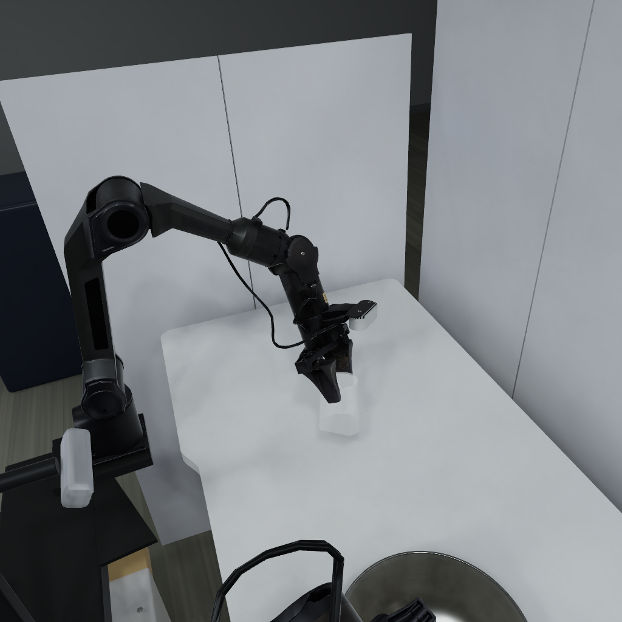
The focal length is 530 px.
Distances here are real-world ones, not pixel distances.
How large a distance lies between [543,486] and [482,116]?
659 mm

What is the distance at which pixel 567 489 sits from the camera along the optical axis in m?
0.82

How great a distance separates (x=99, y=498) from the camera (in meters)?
0.82

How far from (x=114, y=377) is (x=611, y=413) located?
2.538 ft

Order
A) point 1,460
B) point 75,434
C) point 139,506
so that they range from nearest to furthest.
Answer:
1. point 75,434
2. point 139,506
3. point 1,460

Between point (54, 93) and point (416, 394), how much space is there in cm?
85.2

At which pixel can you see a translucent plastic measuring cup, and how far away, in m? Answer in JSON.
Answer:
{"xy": [331, 416], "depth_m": 0.832}

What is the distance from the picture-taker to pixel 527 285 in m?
0.98

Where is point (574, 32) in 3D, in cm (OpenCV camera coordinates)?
(37.2, -39.4, 75.2)

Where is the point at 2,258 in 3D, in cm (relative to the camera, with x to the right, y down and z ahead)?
(-111.5, -19.0, 192.3)

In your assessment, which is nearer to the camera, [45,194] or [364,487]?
[364,487]

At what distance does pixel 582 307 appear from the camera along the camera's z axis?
2.824ft

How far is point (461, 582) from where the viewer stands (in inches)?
25.54

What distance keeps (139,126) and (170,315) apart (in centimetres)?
42.2

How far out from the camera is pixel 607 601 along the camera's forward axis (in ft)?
2.24

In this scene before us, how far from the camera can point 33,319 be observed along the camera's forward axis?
6.828 ft

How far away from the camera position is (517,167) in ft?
3.06

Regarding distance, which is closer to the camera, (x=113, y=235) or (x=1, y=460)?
(x=113, y=235)
